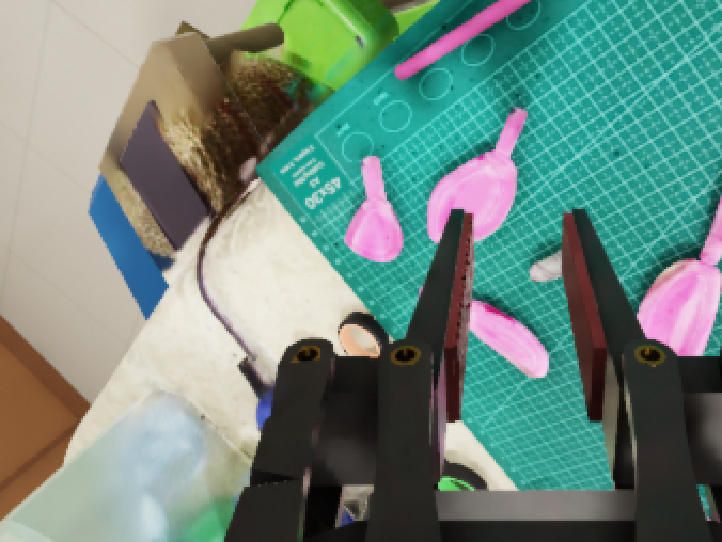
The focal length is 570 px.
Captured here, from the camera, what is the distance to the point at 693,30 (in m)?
0.175

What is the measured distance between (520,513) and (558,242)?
183mm

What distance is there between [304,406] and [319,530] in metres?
0.030

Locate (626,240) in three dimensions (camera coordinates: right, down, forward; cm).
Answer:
(11.9, -1.3, 23.7)

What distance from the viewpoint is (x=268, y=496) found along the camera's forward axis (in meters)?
0.099

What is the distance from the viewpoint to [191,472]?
47.9cm

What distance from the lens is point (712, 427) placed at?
108 mm

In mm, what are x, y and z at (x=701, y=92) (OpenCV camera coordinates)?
(129, -66, 185)

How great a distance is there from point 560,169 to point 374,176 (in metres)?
0.091

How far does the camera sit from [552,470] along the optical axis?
342 millimetres

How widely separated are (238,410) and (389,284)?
20.0 centimetres

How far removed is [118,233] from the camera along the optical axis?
0.915 m

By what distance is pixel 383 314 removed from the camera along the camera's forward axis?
34.3cm

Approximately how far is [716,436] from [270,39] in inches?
26.28

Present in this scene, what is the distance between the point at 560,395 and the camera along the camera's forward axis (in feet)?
1.009

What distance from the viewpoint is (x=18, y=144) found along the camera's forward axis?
184.9cm

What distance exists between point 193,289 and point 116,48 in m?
1.234

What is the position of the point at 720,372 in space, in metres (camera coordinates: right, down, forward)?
(0.071, 0.020, 0.106)
